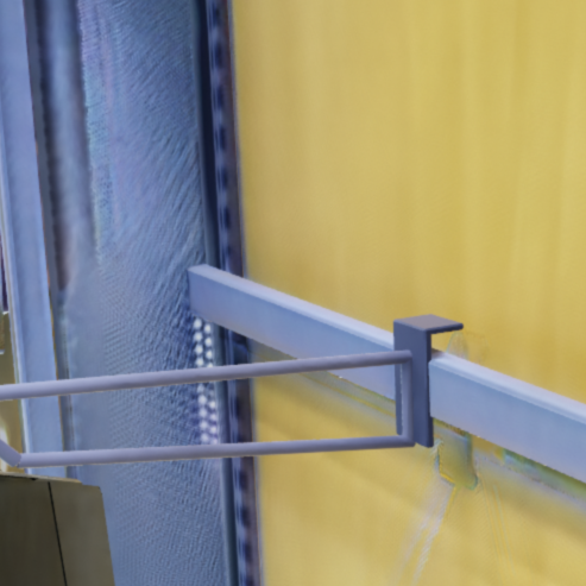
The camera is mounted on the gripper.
**Question:** Checking: how far is the metal display hook at pixel <405, 335> from my camera right now? Give it in mm. Number only.
**Answer:** 599

**Question:** I want to know how far the metal display hook at pixel <405, 335> is from pixel <466, 150>. Give it in mm. Number only.
**Answer:** 89

**Question:** Estimate the distance that separates pixel <247, 550> and pixel <89, 541>. Give it in mm. Number only.
**Answer:** 805

**Question:** Compute the depth of pixel <466, 150> in camera coordinates. Give it in mm. Number only.
**Answer:** 606

**Question:** distance camera pixel <89, 541>
Give it in mm. Number only.
**Answer:** 91

**Question:** Which one's nearer, pixel <484, 227> or pixel <247, 550>?
**Answer:** pixel <484, 227>

**Question:** closer one? pixel <314, 334> / pixel <30, 579>
**Answer:** pixel <30, 579>

